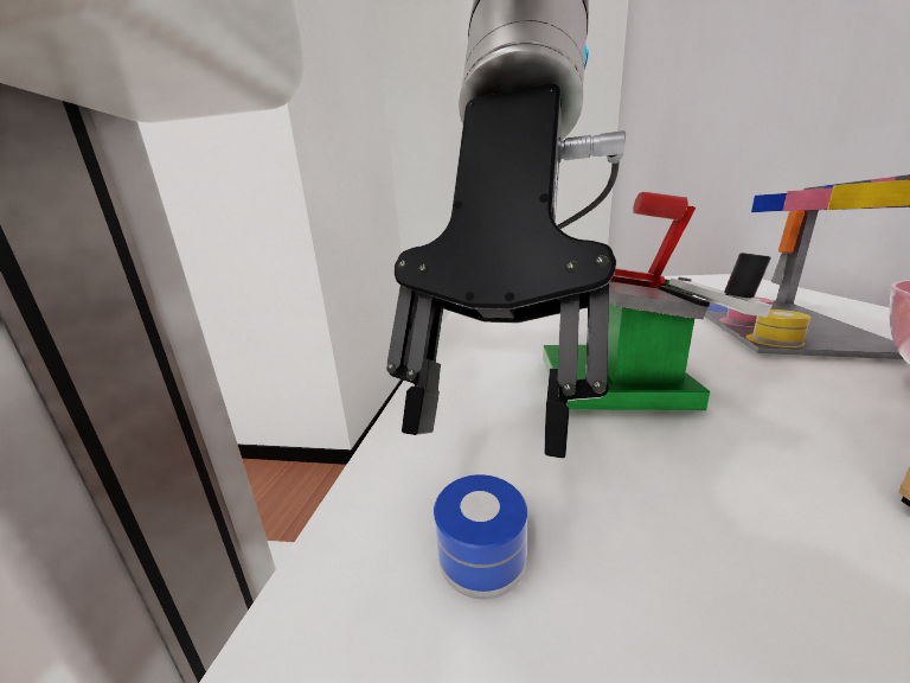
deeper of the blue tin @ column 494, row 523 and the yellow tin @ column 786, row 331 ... yellow tin
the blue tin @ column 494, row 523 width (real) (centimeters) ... 3.5
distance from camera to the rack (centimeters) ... 32.1
